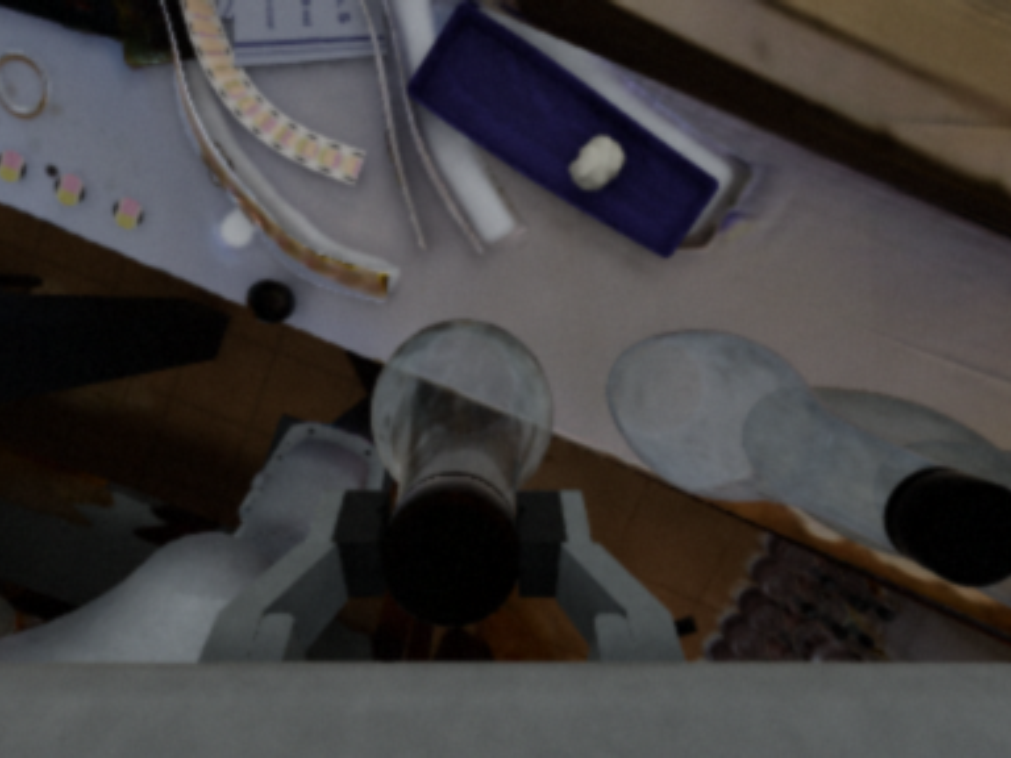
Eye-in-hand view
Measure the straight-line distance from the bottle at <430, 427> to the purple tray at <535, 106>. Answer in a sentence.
The estimated distance from the purple tray at <535, 106> to the bottle at <430, 427> is 12.8 inches.
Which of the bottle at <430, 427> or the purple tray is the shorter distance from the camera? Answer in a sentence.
For the bottle at <430, 427> versus the purple tray, closer to the camera is the bottle.
